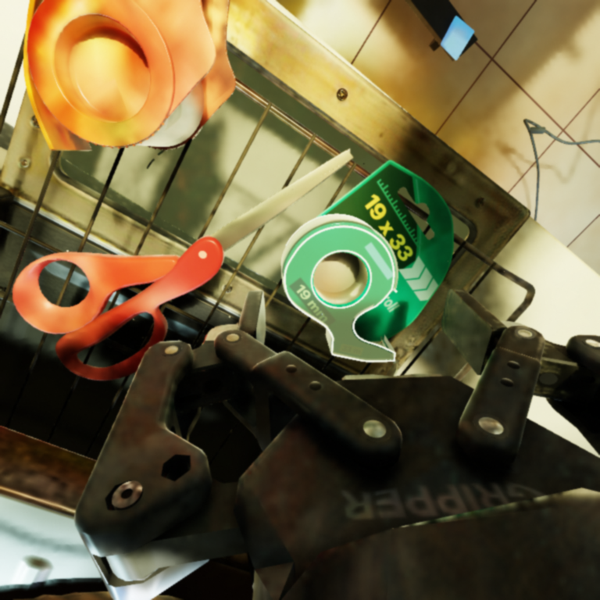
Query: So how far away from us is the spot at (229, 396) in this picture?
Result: 11.4 centimeters
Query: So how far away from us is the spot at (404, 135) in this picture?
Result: 24.0 centimeters
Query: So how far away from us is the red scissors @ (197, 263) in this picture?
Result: 18.7 centimeters
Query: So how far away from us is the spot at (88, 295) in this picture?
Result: 19.5 centimeters
